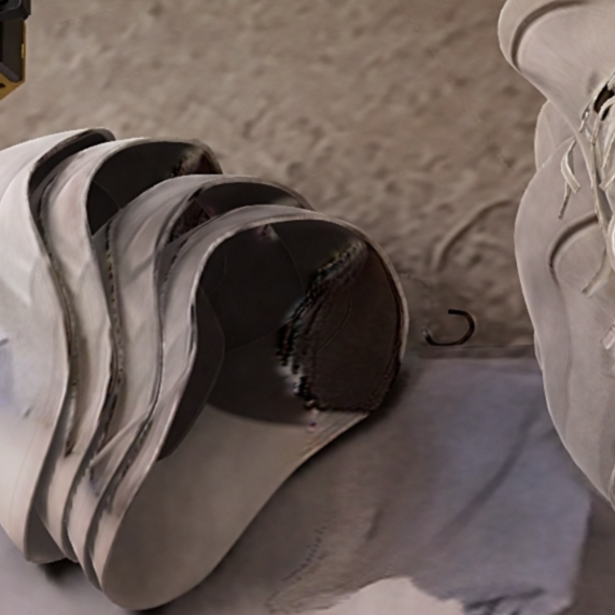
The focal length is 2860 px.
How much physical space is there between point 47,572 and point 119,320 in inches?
5.12

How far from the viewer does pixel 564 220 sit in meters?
1.346

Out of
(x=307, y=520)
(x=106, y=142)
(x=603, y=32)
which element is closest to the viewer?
(x=603, y=32)

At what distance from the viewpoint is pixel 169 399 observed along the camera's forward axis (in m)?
1.342

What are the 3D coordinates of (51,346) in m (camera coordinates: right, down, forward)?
(-0.126, 0.019, 1.405)

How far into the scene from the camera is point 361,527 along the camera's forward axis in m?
1.402

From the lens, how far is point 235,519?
55.50 inches

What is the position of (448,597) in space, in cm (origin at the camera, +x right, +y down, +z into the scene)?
(6.6, 13.6, 134.5)

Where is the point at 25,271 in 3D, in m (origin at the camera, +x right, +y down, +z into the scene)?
(-0.141, -0.018, 1.423)

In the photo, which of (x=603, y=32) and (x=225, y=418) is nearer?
(x=603, y=32)

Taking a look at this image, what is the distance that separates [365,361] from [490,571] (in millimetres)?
157

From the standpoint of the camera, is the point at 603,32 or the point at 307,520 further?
the point at 307,520

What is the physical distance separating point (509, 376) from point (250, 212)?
0.533ft

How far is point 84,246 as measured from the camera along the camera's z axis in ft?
4.617

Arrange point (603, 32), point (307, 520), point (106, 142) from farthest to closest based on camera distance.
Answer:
point (106, 142) > point (307, 520) > point (603, 32)

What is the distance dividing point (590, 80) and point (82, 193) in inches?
10.69

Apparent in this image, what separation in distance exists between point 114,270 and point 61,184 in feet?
0.210

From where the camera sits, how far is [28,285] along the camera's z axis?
1421 millimetres

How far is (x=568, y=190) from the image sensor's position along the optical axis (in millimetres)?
1287

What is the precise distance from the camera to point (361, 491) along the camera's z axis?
1.419 m

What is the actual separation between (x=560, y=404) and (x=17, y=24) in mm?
317

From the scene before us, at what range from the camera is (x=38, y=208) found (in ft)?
4.743
